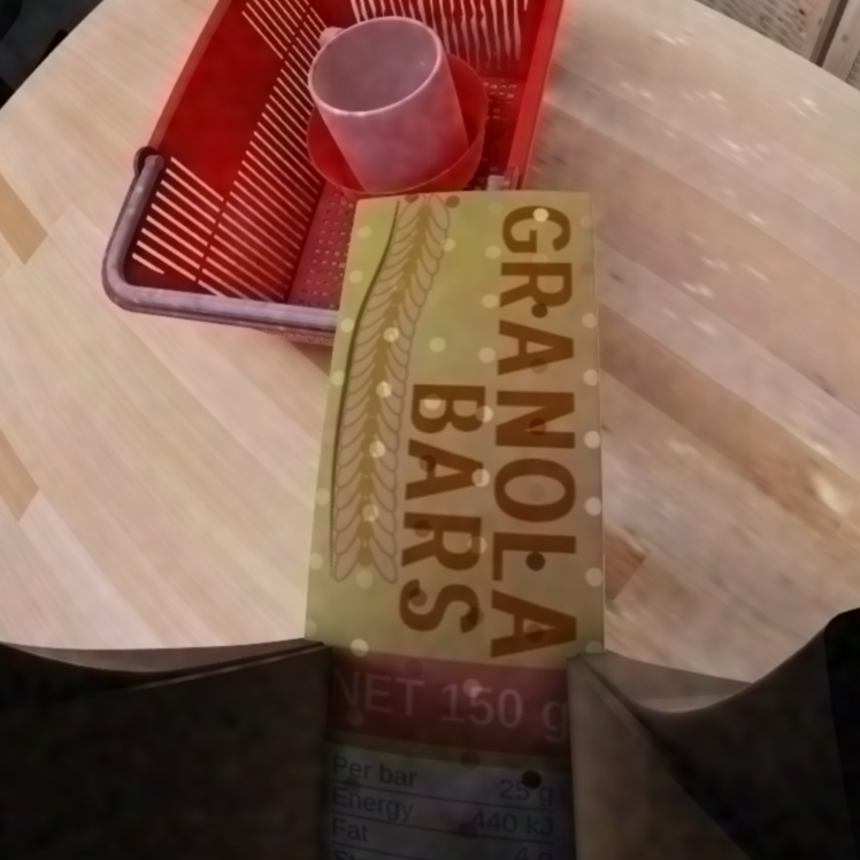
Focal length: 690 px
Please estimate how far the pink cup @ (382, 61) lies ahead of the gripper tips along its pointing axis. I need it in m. 0.359
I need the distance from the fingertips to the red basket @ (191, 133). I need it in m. 0.332
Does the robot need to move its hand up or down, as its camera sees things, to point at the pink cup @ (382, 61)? up
